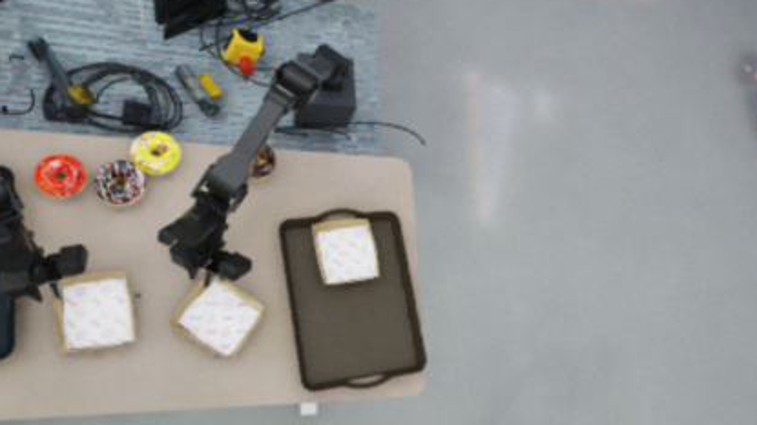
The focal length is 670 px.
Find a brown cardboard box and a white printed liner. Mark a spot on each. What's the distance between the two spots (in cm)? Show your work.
Brown cardboard box: pixel (256, 307), depth: about 145.1 cm
White printed liner: pixel (217, 307), depth: about 143.3 cm
Difference across the image: about 7.7 cm
Depth difference = 145.1 - 143.3 = 1.8 cm
Distance = sqrt(difference across the image^2 + depth difference^2) = sqrt(7.7^2 + 1.8^2) = 7.9 cm
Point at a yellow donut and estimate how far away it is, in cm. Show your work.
Location: (168, 155)
Edges: (155, 131), (155, 175)
Size in pixels = 175 - 131 = 44 px
True size: about 9.8 cm
Distance from the camera = focal length * true size / size in pixels = 670 * 9.8 / 44 = 149.2 cm
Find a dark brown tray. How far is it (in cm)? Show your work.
Location: (387, 342)
Edges: (290, 308), (413, 289)
Size in pixels = sqrt((413 - 290)^2 + (308 - 289)^2) = 124 px
True size: about 28.7 cm
Distance from the camera = focal length * true size / size in pixels = 670 * 28.7 / 124 = 155.1 cm
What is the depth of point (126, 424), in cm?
210.5
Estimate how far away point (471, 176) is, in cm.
280.6
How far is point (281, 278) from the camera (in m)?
1.504
